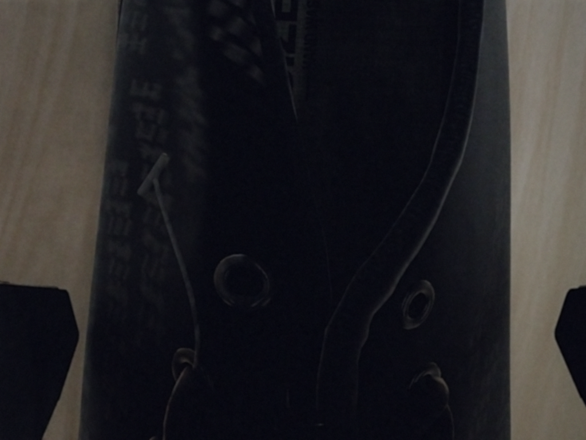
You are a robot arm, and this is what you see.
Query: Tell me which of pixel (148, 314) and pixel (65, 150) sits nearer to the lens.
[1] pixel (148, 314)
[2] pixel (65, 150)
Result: 1
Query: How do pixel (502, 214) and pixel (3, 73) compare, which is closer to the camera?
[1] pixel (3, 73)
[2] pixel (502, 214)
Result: 2
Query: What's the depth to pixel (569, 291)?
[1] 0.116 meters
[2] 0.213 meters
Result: 1
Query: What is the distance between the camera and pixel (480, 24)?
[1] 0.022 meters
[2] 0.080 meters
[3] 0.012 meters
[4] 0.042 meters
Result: 2
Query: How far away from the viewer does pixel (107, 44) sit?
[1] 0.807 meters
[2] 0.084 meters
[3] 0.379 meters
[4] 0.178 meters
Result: 4
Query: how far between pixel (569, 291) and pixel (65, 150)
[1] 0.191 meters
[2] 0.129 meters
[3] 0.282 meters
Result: 2
